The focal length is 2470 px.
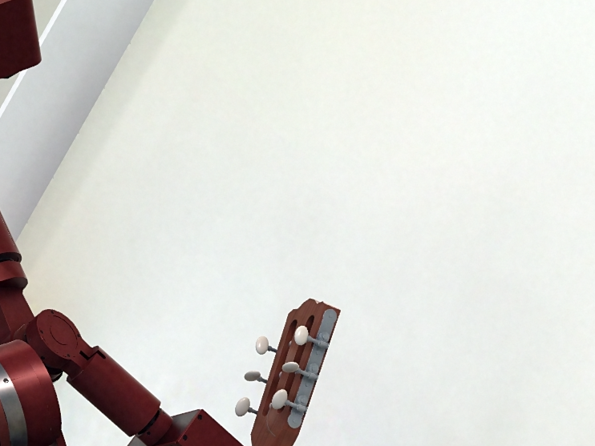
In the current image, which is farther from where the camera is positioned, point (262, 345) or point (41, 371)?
point (262, 345)

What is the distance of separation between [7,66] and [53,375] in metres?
0.39

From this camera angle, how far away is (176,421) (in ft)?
7.89

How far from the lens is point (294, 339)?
2508 mm

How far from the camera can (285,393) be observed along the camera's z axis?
243.8 centimetres

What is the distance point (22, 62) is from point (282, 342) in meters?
0.53

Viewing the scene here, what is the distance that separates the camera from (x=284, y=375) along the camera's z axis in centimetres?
249.4

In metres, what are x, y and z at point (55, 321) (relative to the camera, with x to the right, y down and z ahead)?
(-0.235, 0.096, 2.392)

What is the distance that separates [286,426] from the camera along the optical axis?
2.44m

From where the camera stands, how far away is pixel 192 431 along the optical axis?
7.745 feet

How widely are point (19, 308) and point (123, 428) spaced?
15.7cm

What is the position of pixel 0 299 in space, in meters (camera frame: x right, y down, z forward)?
(-0.291, 0.074, 2.411)

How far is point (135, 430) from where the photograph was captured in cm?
239.8

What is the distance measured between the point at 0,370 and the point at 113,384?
575 millimetres

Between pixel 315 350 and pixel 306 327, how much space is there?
0.133 ft

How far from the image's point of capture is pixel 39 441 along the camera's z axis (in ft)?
6.01

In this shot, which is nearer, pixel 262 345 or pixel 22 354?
pixel 22 354

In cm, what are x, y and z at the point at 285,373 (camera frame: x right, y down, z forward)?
(-1.2, 15.2, 249.2)

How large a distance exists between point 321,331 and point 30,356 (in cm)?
68.1

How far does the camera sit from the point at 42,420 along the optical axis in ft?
5.97
